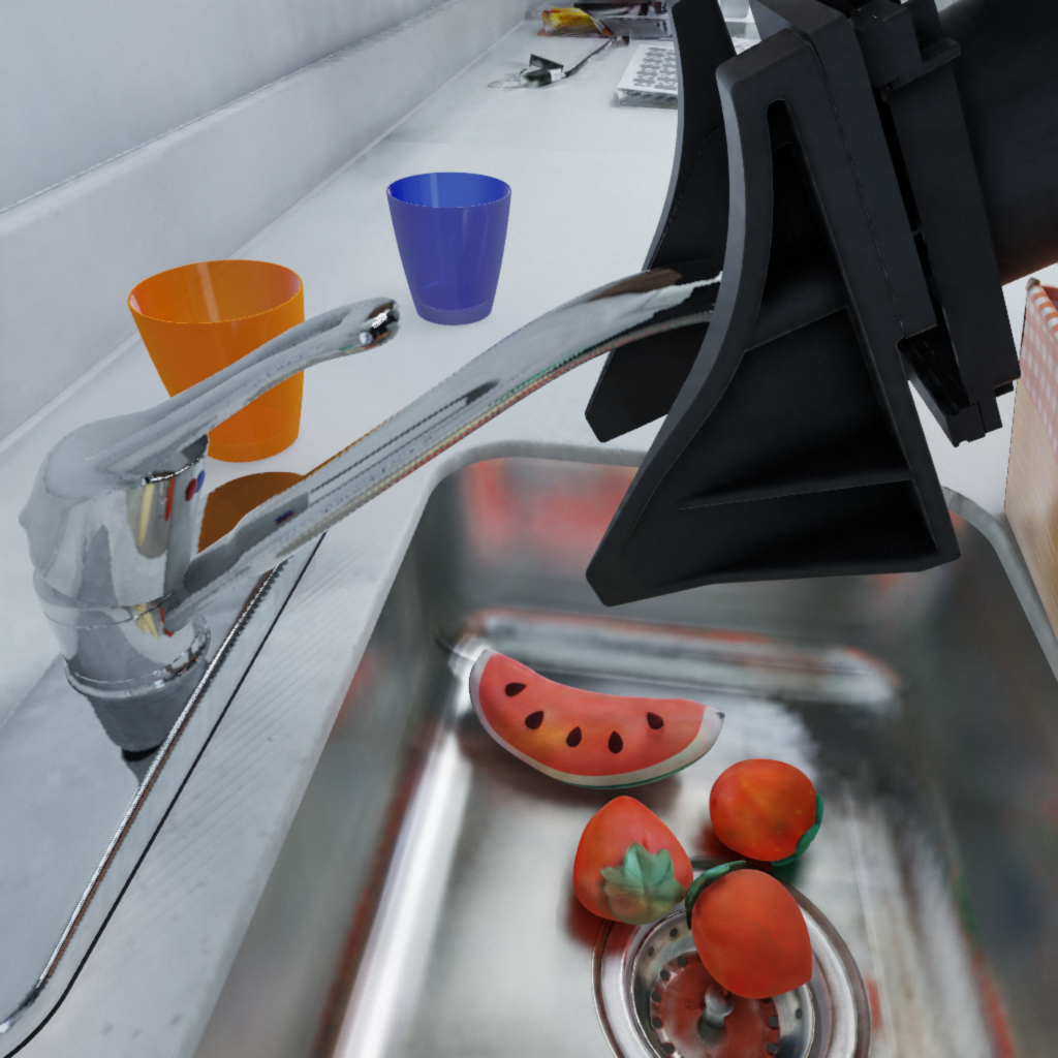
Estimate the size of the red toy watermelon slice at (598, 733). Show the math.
Actual size ≈ 12.0 cm
Edges: (471, 702), (699, 759)
Size in the image = sqrt((699 - 471)^2 + (759 - 702)^2) = 235 px
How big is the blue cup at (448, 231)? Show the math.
Actual size ≈ 10.1 cm
Edges: (448, 172), (448, 325)
Size in the image = 325 - 172 = 153 px
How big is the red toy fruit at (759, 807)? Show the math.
Actual size ≈ 5.2 cm
Edges: (710, 791), (819, 827)
Size in the image = sqrt((819 - 710)^2 + (827 - 791)^2) = 115 px
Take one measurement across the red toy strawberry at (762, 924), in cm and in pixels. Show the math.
Actual size ≈ 4.9 cm
Edges: (697, 951), (800, 909)
Size in the image = sqrt((800 - 697)^2 + (951 - 909)^2) = 111 px
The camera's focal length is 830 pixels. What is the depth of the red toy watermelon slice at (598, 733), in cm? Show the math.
Depth = focal length * actual size / size in the image = 830 * 12.0 / 235 = 42.4 cm
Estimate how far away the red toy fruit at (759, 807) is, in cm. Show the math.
Depth = focal length * actual size / size in the image = 830 * 5.2 / 115 = 37.5 cm
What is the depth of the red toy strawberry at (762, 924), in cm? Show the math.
Depth = focal length * actual size / size in the image = 830 * 4.9 / 111 = 36.6 cm
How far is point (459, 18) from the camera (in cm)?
124.2
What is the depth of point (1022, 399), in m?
0.357
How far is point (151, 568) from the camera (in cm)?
23.9
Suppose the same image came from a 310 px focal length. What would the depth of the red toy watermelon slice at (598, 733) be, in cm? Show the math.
Depth = focal length * actual size / size in the image = 310 * 12.0 / 235 = 15.8 cm
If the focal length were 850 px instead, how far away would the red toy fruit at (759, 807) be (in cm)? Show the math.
Depth = focal length * actual size / size in the image = 850 * 5.2 / 115 = 38.4 cm
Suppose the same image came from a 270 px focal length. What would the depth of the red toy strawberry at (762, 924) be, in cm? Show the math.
Depth = focal length * actual size / size in the image = 270 * 4.9 / 111 = 11.9 cm
